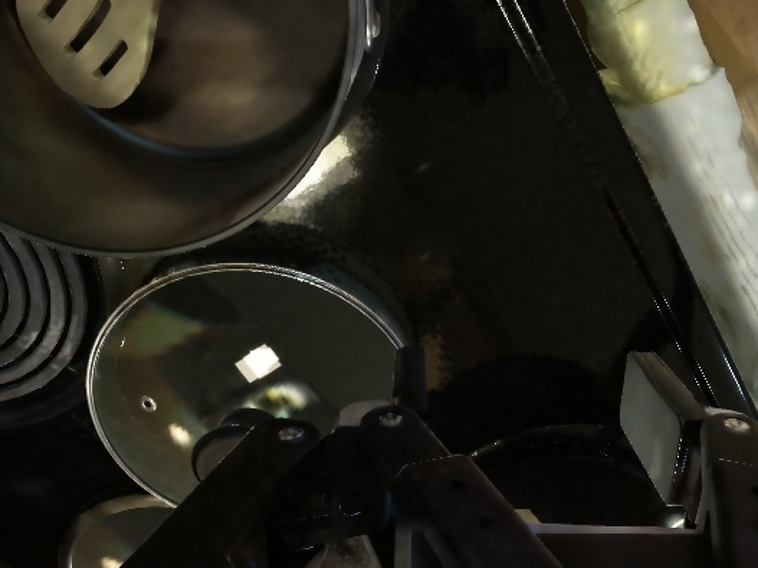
The lateral offset of the wooden spoon at [72, 65] from the gripper fingertips is 189 mm to the left.
Measured along the approach axis, the fingertips are short of the wooden spoon at [72, 65] by 167 mm.
The point at [5, 163] has a depth from the camera of 254 mm.
